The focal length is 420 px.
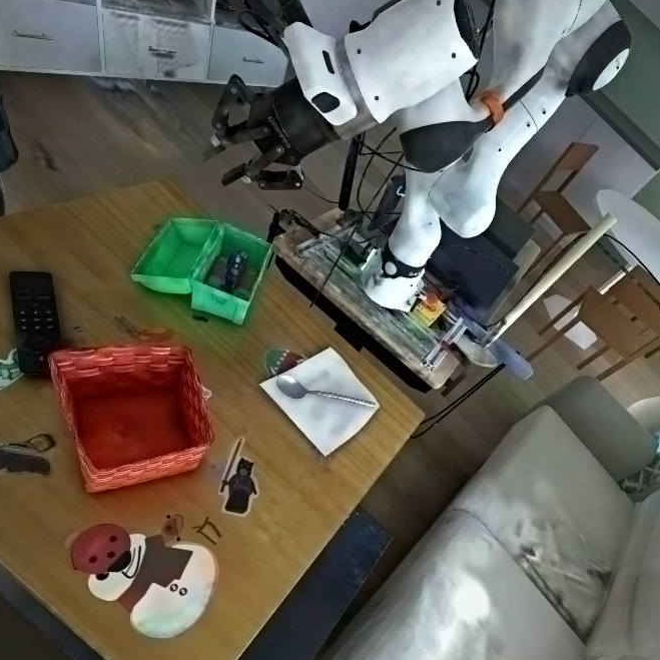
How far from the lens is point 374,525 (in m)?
1.081

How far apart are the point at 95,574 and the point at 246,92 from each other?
0.549m

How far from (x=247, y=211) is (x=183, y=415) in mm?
1940

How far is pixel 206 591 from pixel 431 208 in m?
0.883

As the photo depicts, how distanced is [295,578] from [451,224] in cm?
75.4

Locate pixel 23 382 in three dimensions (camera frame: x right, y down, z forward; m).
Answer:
(-0.335, 0.067, 0.532)

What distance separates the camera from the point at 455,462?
1.786 meters

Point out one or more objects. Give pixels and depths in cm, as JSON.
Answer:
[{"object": "black remote", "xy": [44, 333], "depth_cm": 56.5}, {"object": "cushion", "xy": [625, 484], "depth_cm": 156.9}, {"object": "white sheet", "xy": [328, 417], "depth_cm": 62.3}, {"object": "green lunch box", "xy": [175, 266], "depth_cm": 70.7}, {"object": "red container", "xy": [162, 423], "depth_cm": 54.5}]

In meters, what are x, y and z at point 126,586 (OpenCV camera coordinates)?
(-0.202, 0.262, 0.427)

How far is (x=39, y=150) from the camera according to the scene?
83.24 inches

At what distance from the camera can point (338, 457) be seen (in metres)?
0.590

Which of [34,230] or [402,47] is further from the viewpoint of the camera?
[34,230]

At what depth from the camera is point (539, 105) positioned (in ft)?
2.684

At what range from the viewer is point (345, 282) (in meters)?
1.174

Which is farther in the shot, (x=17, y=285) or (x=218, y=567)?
(x=17, y=285)

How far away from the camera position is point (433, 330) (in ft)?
3.926

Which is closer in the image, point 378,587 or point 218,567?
point 218,567

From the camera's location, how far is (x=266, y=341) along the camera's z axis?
68.0 centimetres
